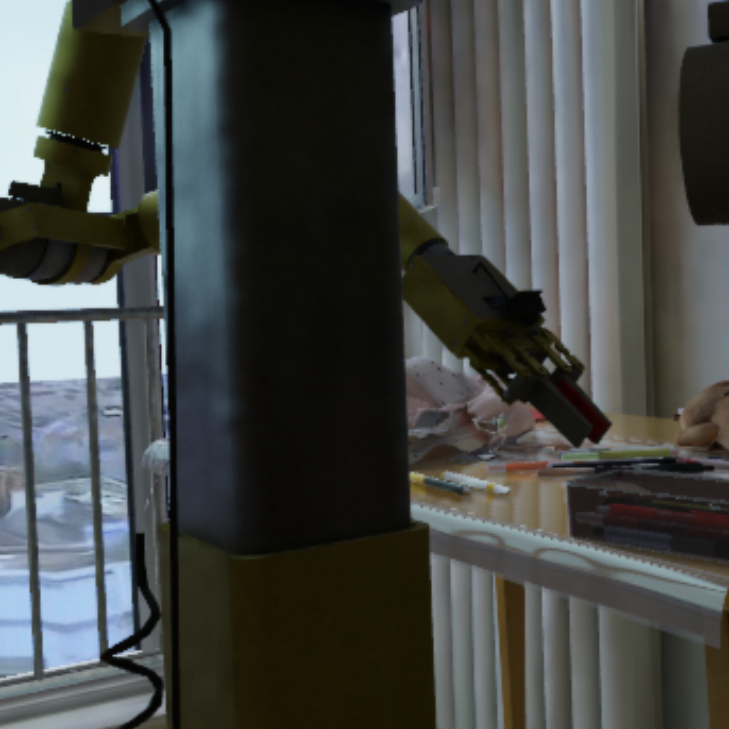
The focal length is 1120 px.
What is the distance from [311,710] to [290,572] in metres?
0.09

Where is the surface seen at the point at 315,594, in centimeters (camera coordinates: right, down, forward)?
(-2.9, 13.8, 68.0)

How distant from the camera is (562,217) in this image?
1911mm

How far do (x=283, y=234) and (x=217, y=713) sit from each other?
0.29 m

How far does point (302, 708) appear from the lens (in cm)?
67.8

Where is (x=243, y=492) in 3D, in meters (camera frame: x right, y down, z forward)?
(-0.071, 0.075, 0.669)

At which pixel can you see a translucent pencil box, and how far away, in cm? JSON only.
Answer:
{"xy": [691, 519], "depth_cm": 83.6}

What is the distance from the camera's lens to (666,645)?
189.2 centimetres

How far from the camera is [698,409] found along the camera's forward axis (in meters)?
1.39

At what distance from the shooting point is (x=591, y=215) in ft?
6.04

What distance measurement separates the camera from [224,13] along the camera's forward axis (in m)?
0.65

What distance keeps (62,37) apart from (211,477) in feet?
1.88

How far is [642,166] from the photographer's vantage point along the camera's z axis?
1.85 metres

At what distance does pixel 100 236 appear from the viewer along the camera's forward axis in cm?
111.8
